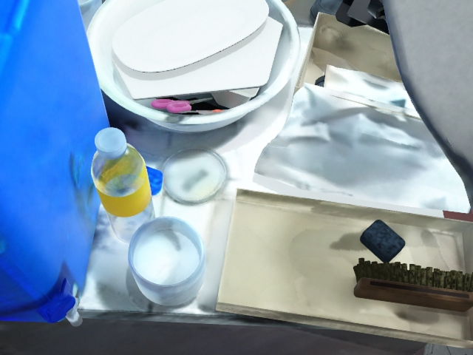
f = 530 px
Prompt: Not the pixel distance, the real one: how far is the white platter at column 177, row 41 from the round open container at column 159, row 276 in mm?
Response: 364mm

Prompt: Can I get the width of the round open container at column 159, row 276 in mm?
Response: 91mm

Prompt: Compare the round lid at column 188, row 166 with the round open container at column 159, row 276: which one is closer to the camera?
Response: the round open container

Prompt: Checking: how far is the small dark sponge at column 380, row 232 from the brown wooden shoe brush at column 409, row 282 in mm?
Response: 75mm

